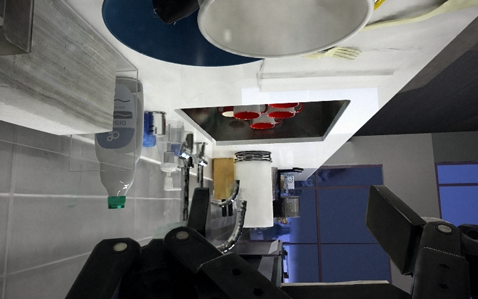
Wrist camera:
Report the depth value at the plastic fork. 514 millimeters.
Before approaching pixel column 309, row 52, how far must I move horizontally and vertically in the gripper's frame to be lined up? 25 millimeters right, 66 millimeters up.
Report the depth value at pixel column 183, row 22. 380 millimeters.
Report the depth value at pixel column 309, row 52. 221 millimeters.
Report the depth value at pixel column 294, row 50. 225 millimeters.
